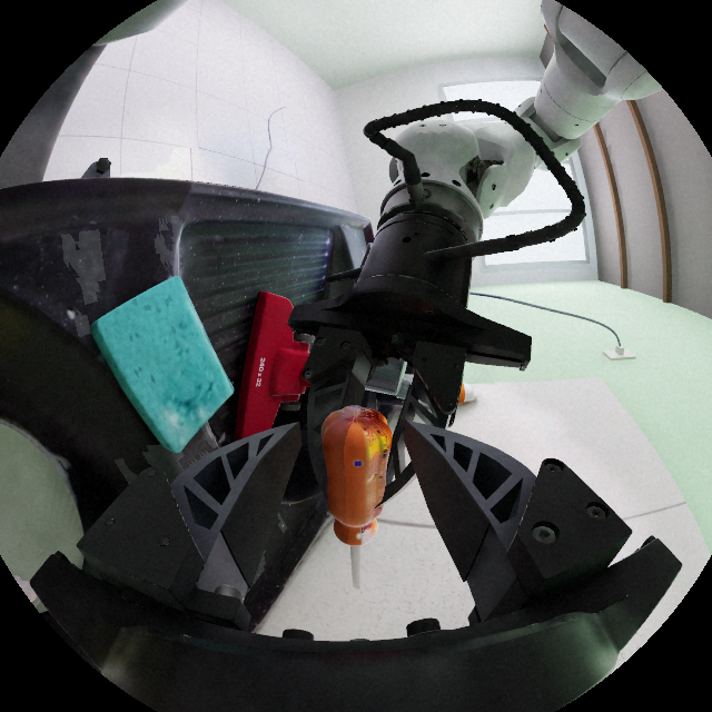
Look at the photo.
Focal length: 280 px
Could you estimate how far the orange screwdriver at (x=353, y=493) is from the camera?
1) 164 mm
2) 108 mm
2)
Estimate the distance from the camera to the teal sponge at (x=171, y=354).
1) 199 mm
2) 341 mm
1)
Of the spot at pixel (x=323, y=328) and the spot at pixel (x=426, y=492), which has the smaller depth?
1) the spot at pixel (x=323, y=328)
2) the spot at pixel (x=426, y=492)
2)
